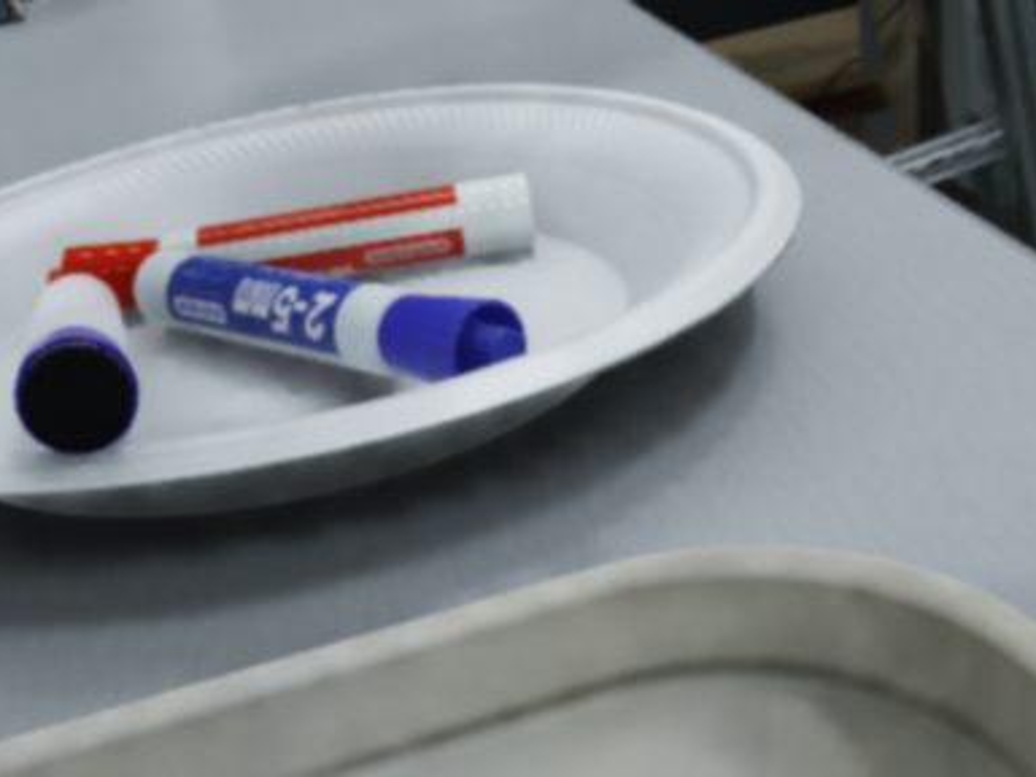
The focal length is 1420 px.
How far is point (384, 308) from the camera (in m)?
0.268
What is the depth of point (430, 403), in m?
0.214
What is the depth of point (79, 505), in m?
0.250
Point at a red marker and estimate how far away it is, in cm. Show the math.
Location: (298, 233)
Opposite edges: (340, 205), (352, 274)
Span in the image = √((352 - 340)² + (274 - 205)²) = 70 px
Actual span ≈ 1.7 cm
Distance from the camera = focal length · actual span / span in the image = 1420 · 1.7 / 70 = 34.5 cm
